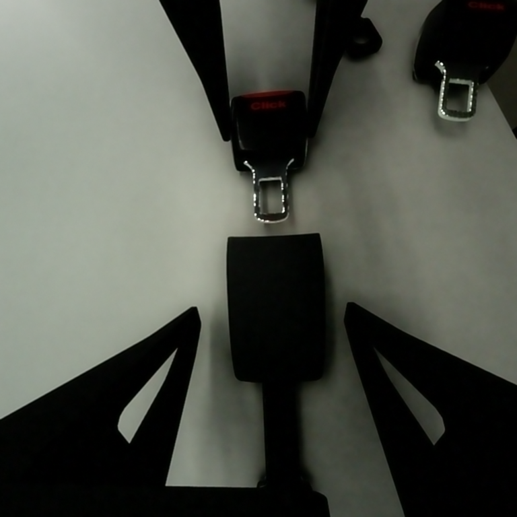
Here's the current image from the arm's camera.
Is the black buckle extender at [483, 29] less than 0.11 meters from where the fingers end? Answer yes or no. No.
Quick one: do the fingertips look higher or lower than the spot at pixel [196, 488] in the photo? Higher.
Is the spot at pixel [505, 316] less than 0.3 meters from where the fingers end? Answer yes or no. Yes.
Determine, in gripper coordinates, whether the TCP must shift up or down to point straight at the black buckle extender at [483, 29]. Up.
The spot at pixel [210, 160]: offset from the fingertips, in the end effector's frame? 0.045 meters left; 0.070 meters up; 0.086 meters forward.
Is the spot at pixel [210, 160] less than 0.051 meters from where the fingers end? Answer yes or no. No.
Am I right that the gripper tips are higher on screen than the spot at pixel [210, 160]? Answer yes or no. No.
